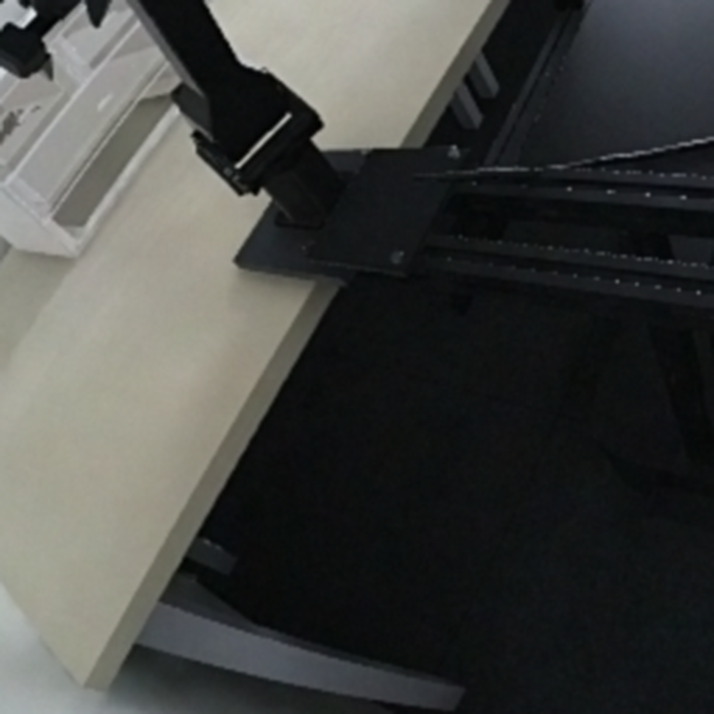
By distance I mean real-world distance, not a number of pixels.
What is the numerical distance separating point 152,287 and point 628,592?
0.839m

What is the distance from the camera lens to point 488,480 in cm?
123.8

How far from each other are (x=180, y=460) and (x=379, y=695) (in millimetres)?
510

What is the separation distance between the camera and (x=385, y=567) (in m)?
1.254

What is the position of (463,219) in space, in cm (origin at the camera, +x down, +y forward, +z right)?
(-11.0, 54.5, 8.6)

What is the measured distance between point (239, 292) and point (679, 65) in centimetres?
43.9

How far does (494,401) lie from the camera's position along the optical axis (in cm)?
131.6

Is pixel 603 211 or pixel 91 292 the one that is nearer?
pixel 603 211

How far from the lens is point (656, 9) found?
1.786 ft

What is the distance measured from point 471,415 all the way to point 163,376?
0.817 metres

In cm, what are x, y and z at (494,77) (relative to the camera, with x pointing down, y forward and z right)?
(-76.8, 176.8, 37.9)

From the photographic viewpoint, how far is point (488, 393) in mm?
1332

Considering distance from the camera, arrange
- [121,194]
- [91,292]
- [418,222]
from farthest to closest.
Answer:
[121,194] → [91,292] → [418,222]

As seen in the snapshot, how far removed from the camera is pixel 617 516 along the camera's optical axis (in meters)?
1.075

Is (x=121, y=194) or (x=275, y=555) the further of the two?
(x=275, y=555)

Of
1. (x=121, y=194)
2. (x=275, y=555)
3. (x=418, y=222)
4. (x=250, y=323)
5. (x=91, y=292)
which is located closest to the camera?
(x=418, y=222)

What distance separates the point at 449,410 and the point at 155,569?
916mm

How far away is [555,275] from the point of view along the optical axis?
1.418 feet

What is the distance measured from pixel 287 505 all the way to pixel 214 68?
1113mm

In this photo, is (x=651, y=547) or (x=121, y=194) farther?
(x=651, y=547)

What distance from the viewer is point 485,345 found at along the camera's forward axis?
1.393 meters

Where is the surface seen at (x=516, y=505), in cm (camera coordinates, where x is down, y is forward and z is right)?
(26.6, 118.3, 27.9)

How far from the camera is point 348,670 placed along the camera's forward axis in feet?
2.592
